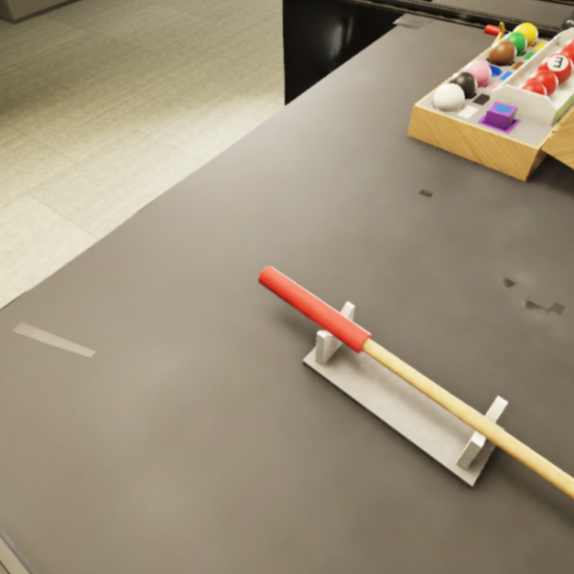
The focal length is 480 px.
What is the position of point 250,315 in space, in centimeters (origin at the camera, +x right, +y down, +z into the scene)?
(-2.9, 2.0, 37.0)

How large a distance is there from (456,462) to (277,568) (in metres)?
0.116

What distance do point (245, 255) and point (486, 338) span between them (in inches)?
7.79

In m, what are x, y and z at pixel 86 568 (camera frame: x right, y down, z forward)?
(-0.108, 0.149, 0.265)

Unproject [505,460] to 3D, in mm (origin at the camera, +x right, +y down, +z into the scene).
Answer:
(130, 102, 302)

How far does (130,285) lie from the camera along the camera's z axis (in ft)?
1.278

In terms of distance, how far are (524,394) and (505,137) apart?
9.91 inches

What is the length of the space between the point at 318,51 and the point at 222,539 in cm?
114.2

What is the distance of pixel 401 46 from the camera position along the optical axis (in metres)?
0.675

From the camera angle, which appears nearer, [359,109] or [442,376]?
[442,376]

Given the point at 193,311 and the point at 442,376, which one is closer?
the point at 442,376

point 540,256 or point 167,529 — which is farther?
point 540,256

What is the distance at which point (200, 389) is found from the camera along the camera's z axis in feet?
1.085

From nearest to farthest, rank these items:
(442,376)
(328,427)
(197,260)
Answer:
(328,427)
(442,376)
(197,260)

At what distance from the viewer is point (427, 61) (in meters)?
0.641

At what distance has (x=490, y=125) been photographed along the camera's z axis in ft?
1.532

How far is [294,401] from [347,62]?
0.508 meters

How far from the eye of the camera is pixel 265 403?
324 millimetres

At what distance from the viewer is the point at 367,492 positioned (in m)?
0.290

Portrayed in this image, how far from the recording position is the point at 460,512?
0.931 ft

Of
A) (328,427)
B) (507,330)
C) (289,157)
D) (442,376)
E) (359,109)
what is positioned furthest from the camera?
(359,109)

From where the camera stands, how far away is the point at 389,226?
1.417ft
